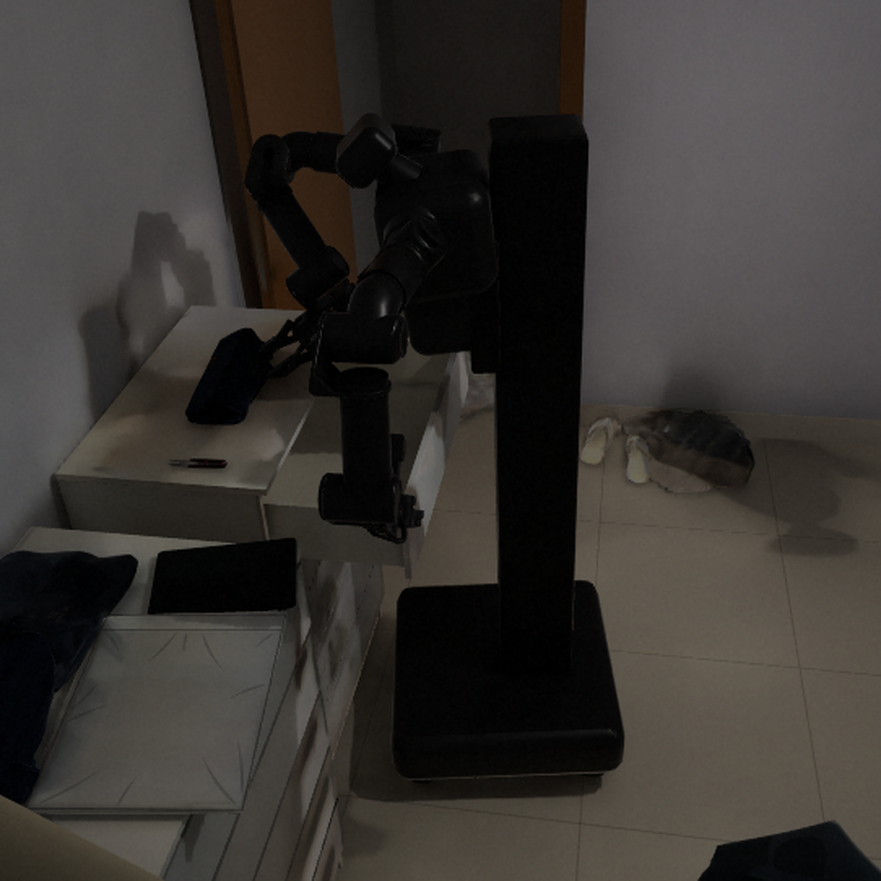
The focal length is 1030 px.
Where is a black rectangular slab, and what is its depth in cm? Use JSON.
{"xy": [260, 577], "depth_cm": 182.0}
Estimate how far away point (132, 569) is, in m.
1.836
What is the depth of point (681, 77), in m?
3.193
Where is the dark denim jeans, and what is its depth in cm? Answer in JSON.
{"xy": [234, 376], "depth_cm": 221.6}
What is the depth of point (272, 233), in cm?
316.4
